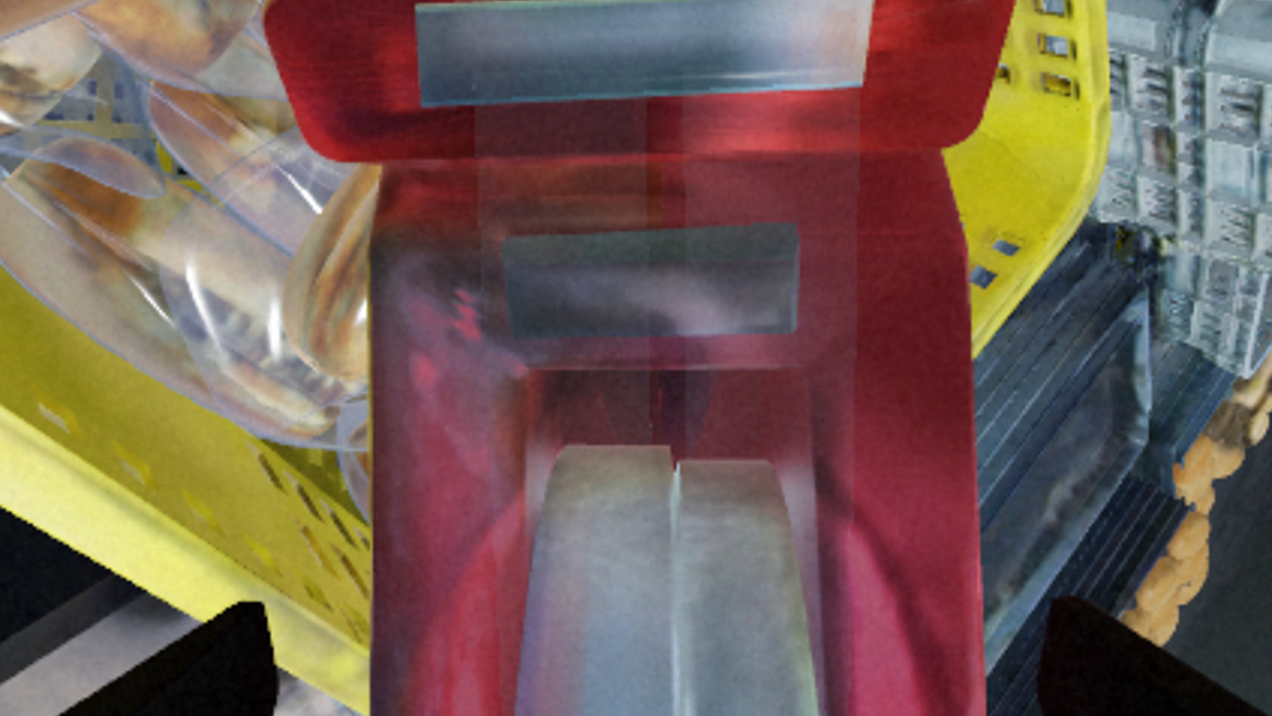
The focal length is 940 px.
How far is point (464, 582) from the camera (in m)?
0.10
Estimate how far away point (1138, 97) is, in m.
1.04
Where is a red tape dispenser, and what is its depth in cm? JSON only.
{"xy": [669, 64], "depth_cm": 6.2}
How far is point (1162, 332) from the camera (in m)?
1.50
